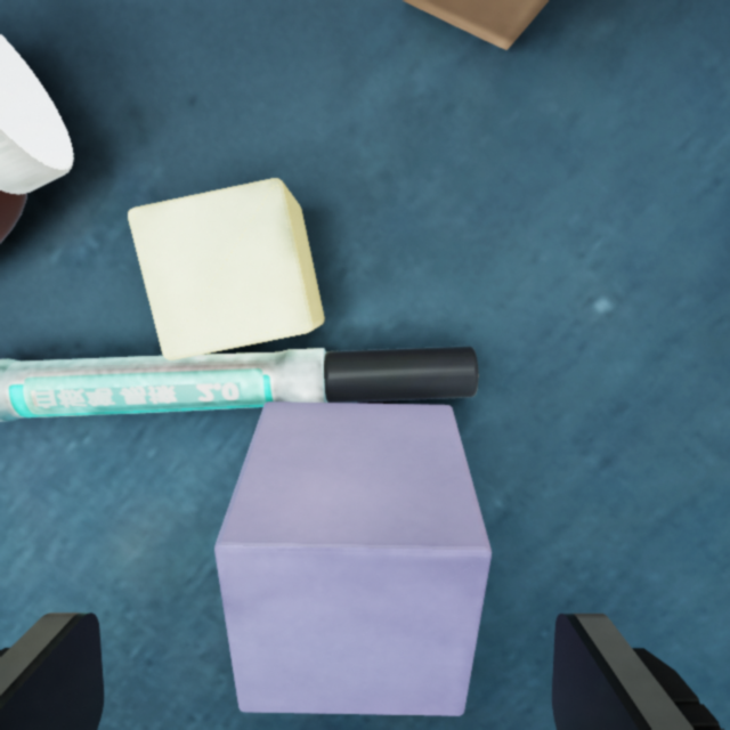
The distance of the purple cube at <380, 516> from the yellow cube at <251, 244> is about 6.4 centimeters.
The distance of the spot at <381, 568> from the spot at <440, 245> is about 9.2 centimeters.
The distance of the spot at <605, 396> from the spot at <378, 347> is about 6.9 centimeters.
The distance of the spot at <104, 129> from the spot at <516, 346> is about 13.2 centimeters.
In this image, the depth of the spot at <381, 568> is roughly 9.3 centimeters.
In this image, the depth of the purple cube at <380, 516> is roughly 9.9 centimeters.
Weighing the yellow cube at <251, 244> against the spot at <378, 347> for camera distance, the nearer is the yellow cube at <251, 244>.
